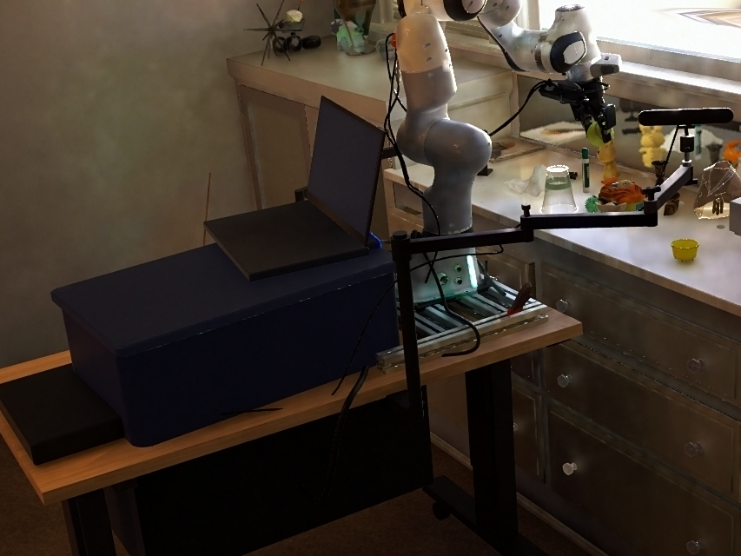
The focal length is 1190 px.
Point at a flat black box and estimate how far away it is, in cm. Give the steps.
Pixel: (32, 404)
Endpoints: (10, 427), (101, 397)
Apparent size = √((101 - 10)² + (427 - 397)²) = 96 px
Actual size ≈ 18.7 cm
Distance = focal length × actual size / apparent size = 1190 × 18.7 / 96 = 231.8 cm
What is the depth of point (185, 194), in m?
4.452
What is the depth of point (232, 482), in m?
2.515
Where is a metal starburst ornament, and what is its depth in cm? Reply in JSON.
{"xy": [274, 28], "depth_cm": 414.4}
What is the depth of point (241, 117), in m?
4.463
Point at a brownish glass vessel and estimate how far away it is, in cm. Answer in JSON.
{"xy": [359, 27], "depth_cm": 407.1}
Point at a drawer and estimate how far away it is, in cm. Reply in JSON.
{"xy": [678, 347], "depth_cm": 258.9}
